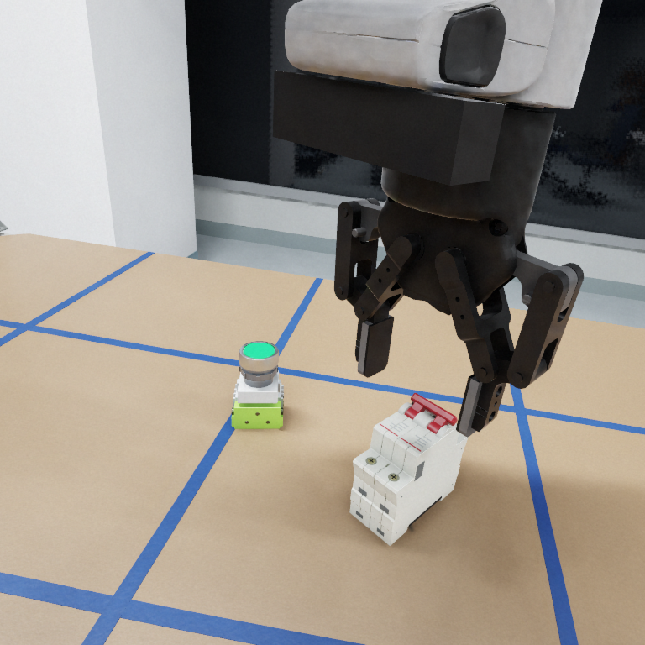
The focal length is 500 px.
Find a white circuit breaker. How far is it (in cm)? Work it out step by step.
Pixel: (421, 462)
Edge pixels: (354, 517), (455, 415)
Apparent span = √((455 − 354)² + (517 − 415)²) = 144 px
Actual span ≈ 9.4 cm
Depth = focal length × actual span ÷ apparent span = 500 × 9.4 ÷ 144 = 32.6 cm
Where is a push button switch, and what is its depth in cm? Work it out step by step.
Pixel: (265, 385)
Edge pixels: (257, 340), (257, 429)
Apparent span = 429 − 340 = 89 px
Actual span ≈ 6.9 cm
Depth = focal length × actual span ÷ apparent span = 500 × 6.9 ÷ 89 = 38.8 cm
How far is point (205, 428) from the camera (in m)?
0.39
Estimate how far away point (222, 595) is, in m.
0.27
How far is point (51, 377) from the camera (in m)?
0.42
